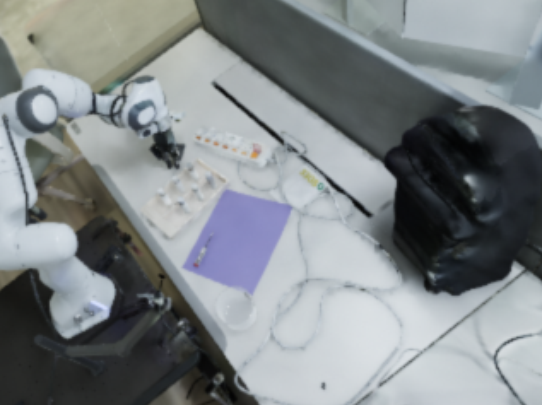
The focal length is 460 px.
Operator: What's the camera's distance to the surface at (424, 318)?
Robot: 1.23 metres
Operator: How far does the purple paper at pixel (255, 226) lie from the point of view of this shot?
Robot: 1.47 metres
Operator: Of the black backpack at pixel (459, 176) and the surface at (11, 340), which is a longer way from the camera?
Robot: the surface at (11, 340)
